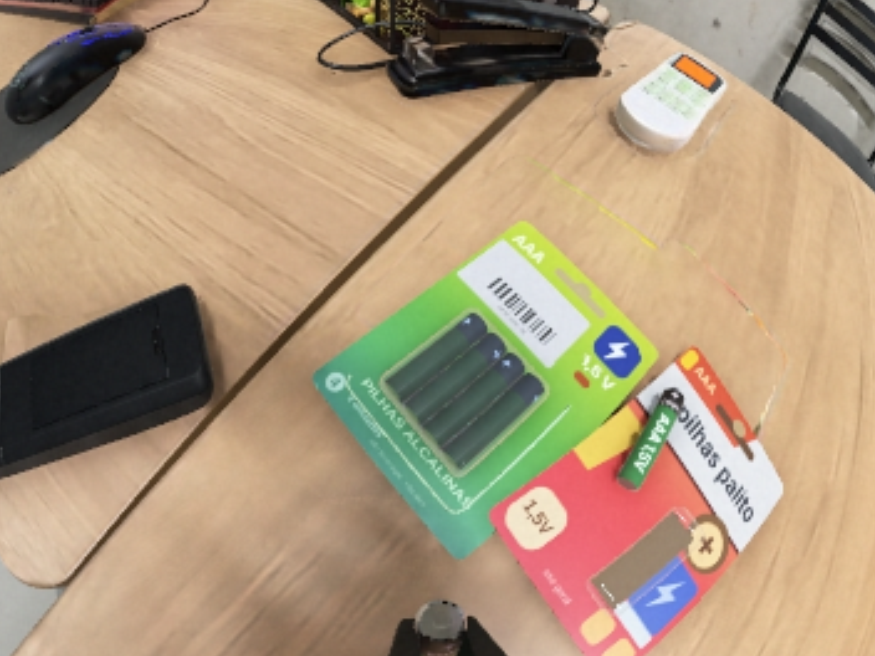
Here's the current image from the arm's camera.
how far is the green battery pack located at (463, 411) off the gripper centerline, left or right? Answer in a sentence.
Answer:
Laterally, the green battery pack located at (463, 411) lies away from the gripper tips by 1.6 cm right.
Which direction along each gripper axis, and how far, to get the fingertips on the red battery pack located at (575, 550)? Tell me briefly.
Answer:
Go 5.6 cm right, 2.3 cm down and 5.0 cm forward.
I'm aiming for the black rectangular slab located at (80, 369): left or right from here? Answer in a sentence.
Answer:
To grasp the black rectangular slab located at (80, 369), the jaws have to slide left.
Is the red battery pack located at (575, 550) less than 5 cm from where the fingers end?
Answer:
No.
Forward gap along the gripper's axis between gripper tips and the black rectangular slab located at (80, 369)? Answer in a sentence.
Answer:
In the gripper's forward direction, the gap from the tips to the black rectangular slab located at (80, 369) measures 7.3 cm.
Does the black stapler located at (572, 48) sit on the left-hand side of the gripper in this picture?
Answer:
No.
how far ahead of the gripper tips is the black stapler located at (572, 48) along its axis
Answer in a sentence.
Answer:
Projected onto the approach axis, the distance from the fingertips to the black stapler located at (572, 48) comes to 20.8 cm.
